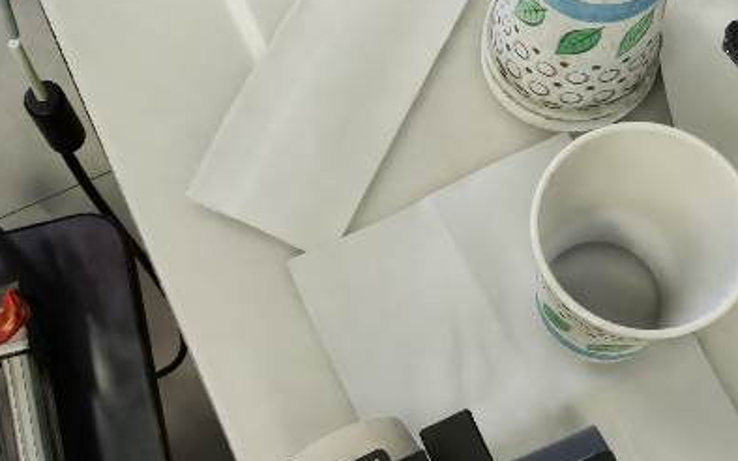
How far from the camera would you say the folded white napkin at (x=311, y=124) is, in cm? Round it.
Answer:
62 centimetres
I'd like to know the distance between pixel (x=51, y=210) and the folded white napkin at (x=311, y=124). (Unit: cm) Round it.
Answer:
98 centimetres
What's the camera's distance to pixel (x=51, y=210), in cm? Round it.
Answer:
153 centimetres
